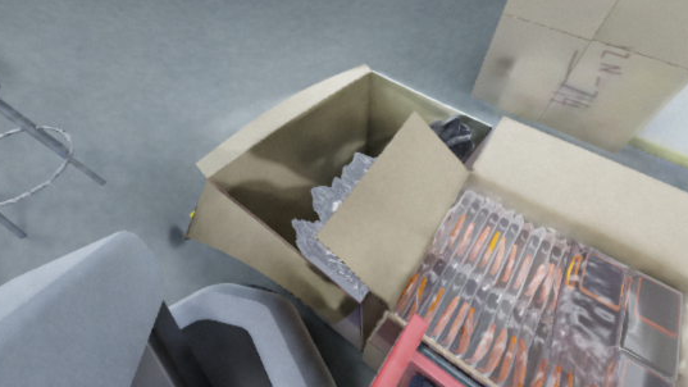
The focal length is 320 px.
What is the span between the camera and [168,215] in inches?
48.26

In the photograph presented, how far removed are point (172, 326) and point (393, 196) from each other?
45.9 centimetres

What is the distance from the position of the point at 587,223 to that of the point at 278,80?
5.077 ft

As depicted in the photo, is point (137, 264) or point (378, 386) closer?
point (378, 386)

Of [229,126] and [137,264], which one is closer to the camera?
[137,264]

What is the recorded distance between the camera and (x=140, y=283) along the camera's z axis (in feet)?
1.59

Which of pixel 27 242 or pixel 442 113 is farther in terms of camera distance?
pixel 27 242

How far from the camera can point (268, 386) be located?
0.65m

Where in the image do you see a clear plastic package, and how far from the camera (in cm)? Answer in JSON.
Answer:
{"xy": [601, 306], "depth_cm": 48.4}

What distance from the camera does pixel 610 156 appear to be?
4.520 feet

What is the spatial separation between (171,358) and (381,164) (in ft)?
1.49

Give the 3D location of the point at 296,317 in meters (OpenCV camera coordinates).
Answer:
(-0.118, 0.311, 0.812)

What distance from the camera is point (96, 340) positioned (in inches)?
12.59

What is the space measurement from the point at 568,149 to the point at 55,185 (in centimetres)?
175.1

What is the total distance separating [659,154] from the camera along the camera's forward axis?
53.78 inches

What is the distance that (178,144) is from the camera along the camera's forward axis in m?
1.44

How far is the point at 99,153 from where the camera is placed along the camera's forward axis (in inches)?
55.48

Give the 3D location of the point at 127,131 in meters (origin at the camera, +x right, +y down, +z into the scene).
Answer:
(-0.998, -0.291, 1.485)
